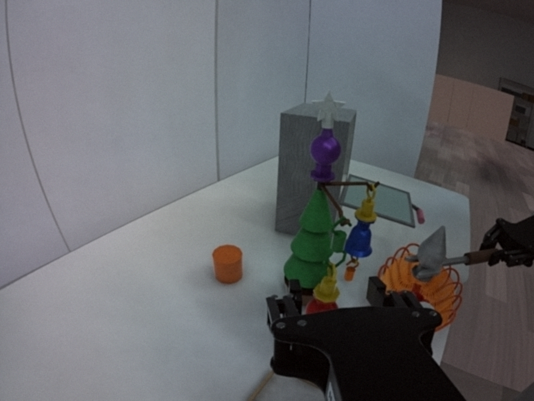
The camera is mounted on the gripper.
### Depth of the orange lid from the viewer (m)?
0.366 metres

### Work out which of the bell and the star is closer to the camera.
the star

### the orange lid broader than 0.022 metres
yes

